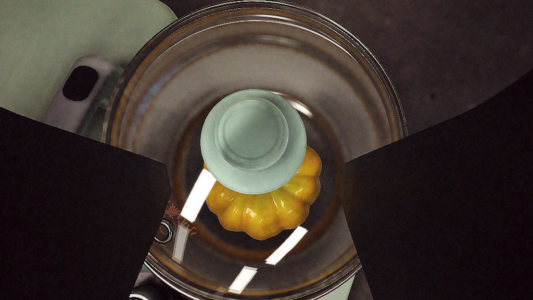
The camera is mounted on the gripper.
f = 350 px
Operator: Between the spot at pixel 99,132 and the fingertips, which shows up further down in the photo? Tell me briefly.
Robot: In the photo, the fingertips appear further down.
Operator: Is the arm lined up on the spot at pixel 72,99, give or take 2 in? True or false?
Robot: False
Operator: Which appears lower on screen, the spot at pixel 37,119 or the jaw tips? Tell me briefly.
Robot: The jaw tips are lower in the picture.
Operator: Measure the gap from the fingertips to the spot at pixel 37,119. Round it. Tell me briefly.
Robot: 8 in in a straight line.
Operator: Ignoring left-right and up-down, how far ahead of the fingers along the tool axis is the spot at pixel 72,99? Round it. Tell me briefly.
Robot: Close to 4 in.
